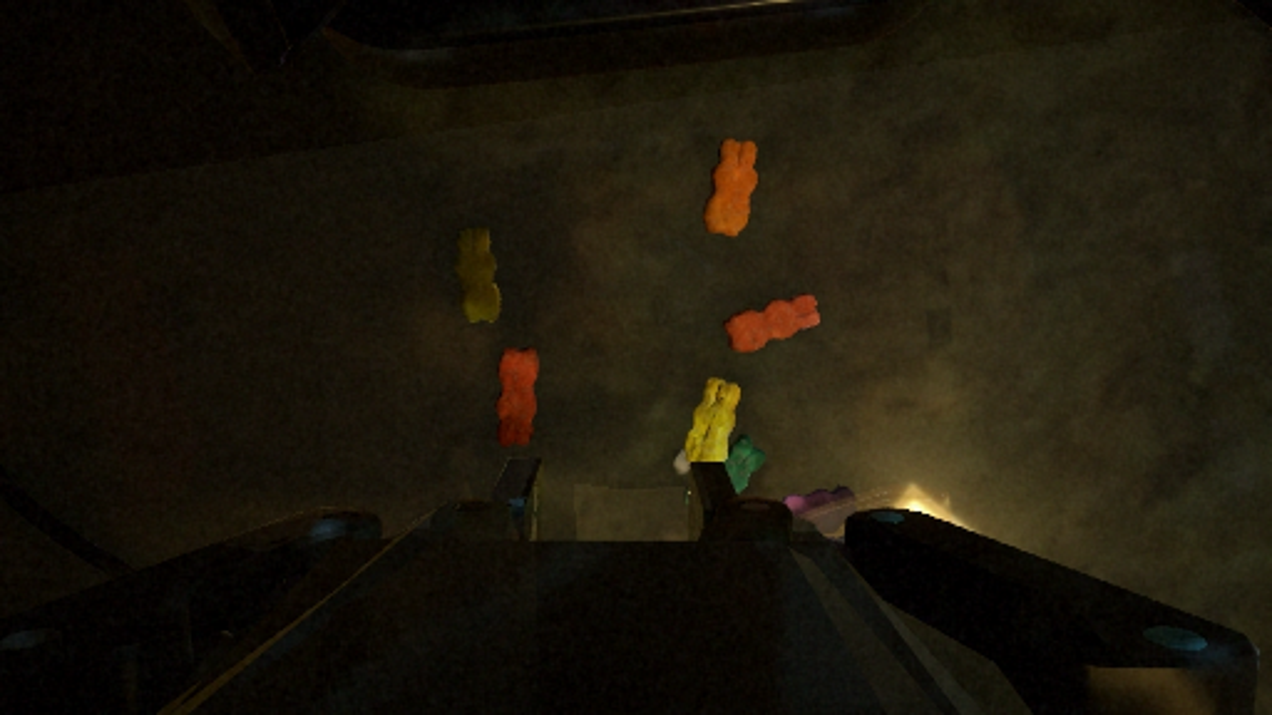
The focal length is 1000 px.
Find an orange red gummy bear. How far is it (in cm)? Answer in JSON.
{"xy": [513, 420], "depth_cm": 30.6}
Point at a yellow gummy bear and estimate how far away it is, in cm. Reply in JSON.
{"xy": [480, 266], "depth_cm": 30.1}
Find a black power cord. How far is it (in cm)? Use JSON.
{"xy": [98, 554], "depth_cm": 30.9}
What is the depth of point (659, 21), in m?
0.26
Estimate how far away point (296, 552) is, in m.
0.13
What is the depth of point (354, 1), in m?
0.26
